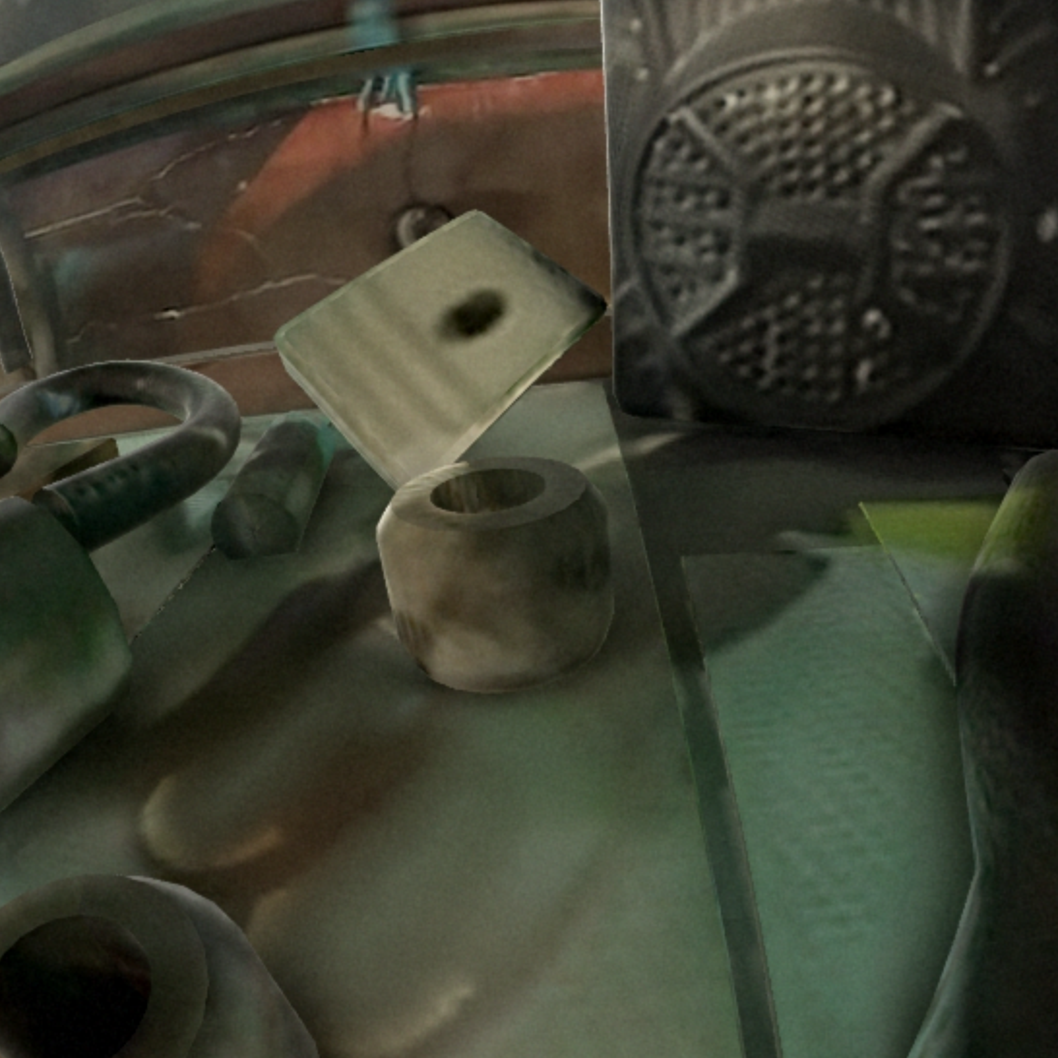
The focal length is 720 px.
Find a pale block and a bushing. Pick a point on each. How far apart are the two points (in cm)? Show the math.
Pale block: pixel (491, 340), depth ≈ 10.1 cm
Bushing: pixel (464, 531), depth ≈ 6.4 cm
Difference in the image plane ≈ 2.5 cm
Depth difference = 10.1 - 6.4 = 3.7 cm
Total distance = √(difference in the image plane² + depth difference²) = √(2.5² + 3.7²) = 4.5 cm
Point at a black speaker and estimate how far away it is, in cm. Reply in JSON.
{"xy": [795, 95], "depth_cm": 11.5}
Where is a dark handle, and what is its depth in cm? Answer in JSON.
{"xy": [1053, 1002], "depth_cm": 2.5}
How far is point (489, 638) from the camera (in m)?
0.07
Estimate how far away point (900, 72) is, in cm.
10.5
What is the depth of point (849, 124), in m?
0.11
